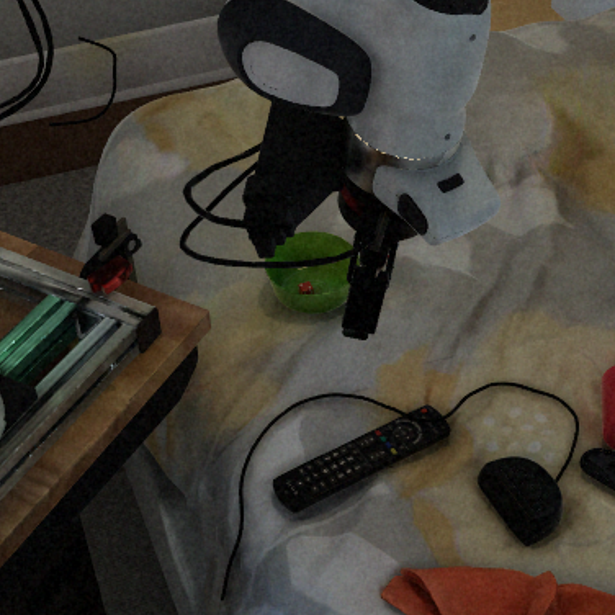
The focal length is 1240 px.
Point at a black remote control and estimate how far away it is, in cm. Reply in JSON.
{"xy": [329, 465], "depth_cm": 136.8}
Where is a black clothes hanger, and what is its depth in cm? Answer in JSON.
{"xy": [602, 463], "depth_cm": 139.2}
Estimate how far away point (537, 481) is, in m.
1.34
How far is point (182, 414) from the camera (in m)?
1.49
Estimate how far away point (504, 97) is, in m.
1.92
